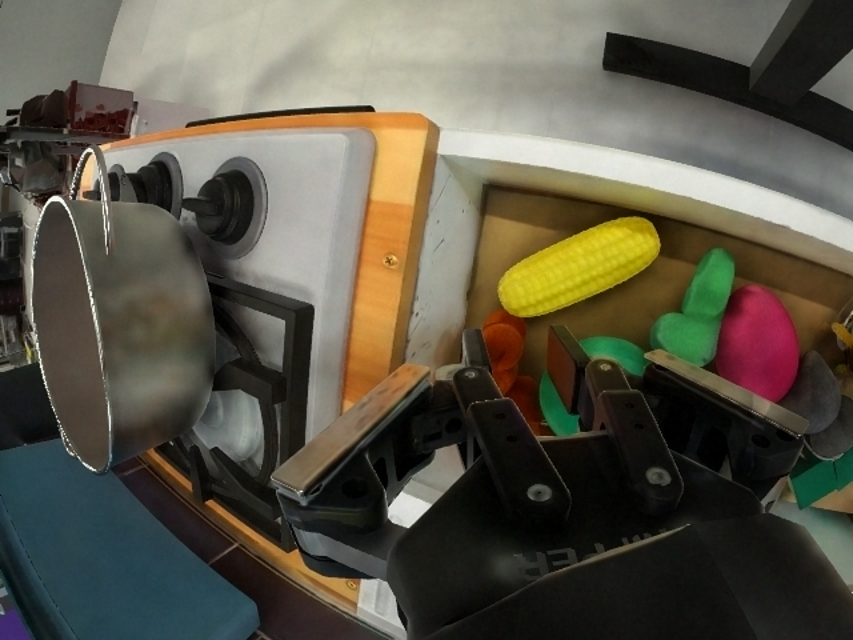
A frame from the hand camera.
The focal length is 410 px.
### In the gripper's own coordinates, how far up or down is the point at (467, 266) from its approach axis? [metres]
up by 0.016

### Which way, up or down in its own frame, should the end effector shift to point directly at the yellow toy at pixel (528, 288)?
up

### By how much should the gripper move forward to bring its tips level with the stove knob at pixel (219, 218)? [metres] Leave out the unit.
0.012

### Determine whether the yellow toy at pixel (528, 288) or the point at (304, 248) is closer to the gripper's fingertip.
yellow toy at pixel (528, 288)

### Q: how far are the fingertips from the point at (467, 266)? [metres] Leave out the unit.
0.074

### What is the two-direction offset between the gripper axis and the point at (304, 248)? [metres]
left by 0.088 and up by 0.039

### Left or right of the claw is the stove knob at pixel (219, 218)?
left

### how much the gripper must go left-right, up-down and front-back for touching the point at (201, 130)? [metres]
left by 0.175, up by 0.104 and forward by 0.077

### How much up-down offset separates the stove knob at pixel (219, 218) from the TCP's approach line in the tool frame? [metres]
up by 0.054

